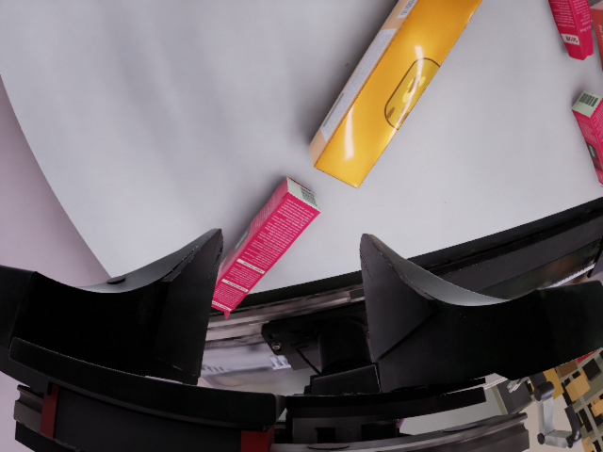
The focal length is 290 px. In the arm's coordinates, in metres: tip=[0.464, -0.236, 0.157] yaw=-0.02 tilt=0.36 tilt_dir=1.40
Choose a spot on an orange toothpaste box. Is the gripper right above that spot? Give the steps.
Orange toothpaste box: at (371, 107)
Where the gripper would land: (286, 145)
Gap right in the picture ≈ 0.055 m
Gap up in the picture ≈ 0.045 m
Picture right, in the arm's axes = (cos(yaw), sin(yaw)) = (cos(-0.02), sin(-0.02)) = (1.000, -0.020)
Picture up, in the arm's axes = (-sin(yaw), cos(yaw)) = (0.020, 1.000)
Move = gap right · picture right + gap up · picture up = 0.055 · (1.000, -0.020) + 0.045 · (0.020, 1.000) = (0.056, 0.044) m
New position = tip + move = (0.464, -0.236) + (0.056, 0.044) = (0.520, -0.192) m
Length of the move = √(0.056² + 0.044²) = 0.071 m
Lined up (within 0.02 m)? 0.071 ≥ 0.02, so no
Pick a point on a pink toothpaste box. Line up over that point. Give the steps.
Pink toothpaste box: at (232, 284)
Where the gripper would land: (286, 145)
Gap right in the picture ≈ -0.054 m
Gap up in the picture ≈ -0.131 m
Picture right, in the arm's axes = (cos(yaw), sin(yaw)) = (cos(-0.02), sin(-0.02)) = (1.000, -0.020)
Picture up, in the arm's axes = (-sin(yaw), cos(yaw)) = (0.020, 1.000)
Move = gap right · picture right + gap up · picture up = -0.054 · (1.000, -0.020) + (-0.131) · (0.020, 1.000) = (-0.057, -0.130) m
New position = tip + move = (0.464, -0.236) + (-0.057, -0.130) = (0.407, -0.366) m
Length of the move = √((-0.057)² + (-0.130)²) = 0.142 m
Lined up to begin with (within 0.02 m)? 0.142 ≥ 0.02, so no
